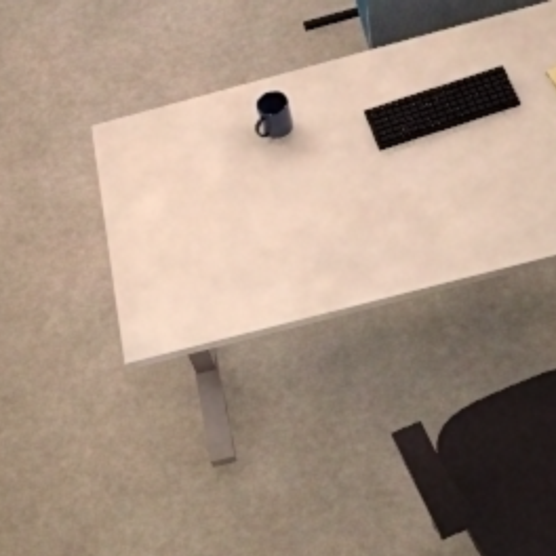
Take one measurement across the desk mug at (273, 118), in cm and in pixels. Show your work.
True size ~ 11.7 cm
Endpoints: (273, 91), (273, 138)
Size in pixels = 138 - 91 = 47 px
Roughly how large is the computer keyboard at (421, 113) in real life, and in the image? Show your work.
True size ~ 35.7 cm
Endpoints: (371, 130), (511, 85)
Size in pixels = sqrt((511 - 371)**2 + (130 - 85)**2) = 147 px
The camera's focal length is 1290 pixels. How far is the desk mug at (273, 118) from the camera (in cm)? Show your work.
Depth = focal length * true size / size in pixels = 1290 * 11.7 / 47 = 321.1 cm
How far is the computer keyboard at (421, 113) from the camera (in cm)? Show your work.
Depth = focal length * true size / size in pixels = 1290 * 35.7 / 147 = 313.3 cm
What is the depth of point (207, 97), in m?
3.36
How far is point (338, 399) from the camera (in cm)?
365.0
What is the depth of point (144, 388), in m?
3.81
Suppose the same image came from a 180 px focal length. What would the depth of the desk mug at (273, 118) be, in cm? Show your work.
Depth = focal length * true size / size in pixels = 180 * 11.7 / 47 = 44.8 cm
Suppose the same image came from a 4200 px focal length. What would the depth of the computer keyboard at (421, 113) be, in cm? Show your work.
Depth = focal length * true size / size in pixels = 4200 * 35.7 / 147 = 1020.0 cm
